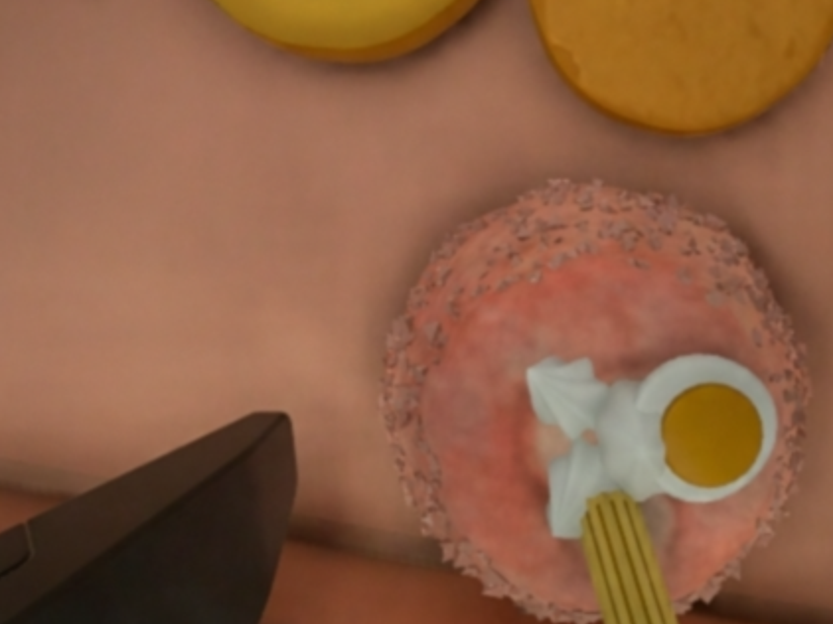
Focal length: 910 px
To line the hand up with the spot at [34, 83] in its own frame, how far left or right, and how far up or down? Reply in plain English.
It's 7.8 cm left and 3.9 cm up.
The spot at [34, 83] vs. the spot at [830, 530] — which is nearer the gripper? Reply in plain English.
Go with the spot at [830, 530].
